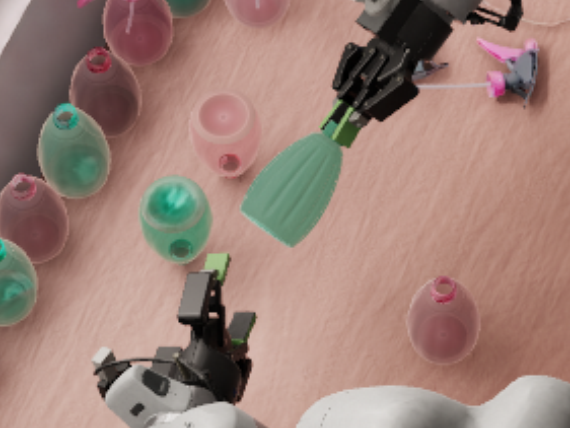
The distance of the pink empty bottle at [23, 205] from the teal empty bottle at [270, 205] is about 32 cm.
The pink empty bottle at [23, 205] appears at a camera distance of 335 cm.
The teal empty bottle at [270, 205] appears at a camera distance of 320 cm.
